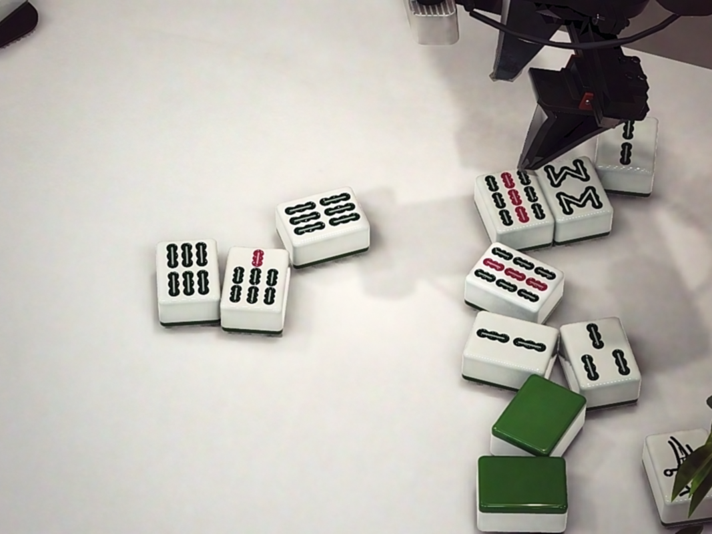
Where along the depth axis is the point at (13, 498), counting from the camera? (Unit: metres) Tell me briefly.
It's roughly 1.3 m from the lens.
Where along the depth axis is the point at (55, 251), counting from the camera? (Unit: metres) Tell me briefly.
It's roughly 1.4 m from the lens.
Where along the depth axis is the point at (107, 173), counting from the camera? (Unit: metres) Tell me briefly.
It's roughly 1.5 m from the lens.
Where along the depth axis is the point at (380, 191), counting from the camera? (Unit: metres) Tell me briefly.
It's roughly 1.5 m from the lens.
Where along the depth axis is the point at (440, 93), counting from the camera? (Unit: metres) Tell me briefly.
It's roughly 1.5 m from the lens.
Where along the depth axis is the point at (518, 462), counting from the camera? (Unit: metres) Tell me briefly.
It's roughly 1.3 m from the lens.
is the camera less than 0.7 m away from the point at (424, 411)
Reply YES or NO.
NO.
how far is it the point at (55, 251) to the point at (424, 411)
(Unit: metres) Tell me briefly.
It's about 0.2 m.
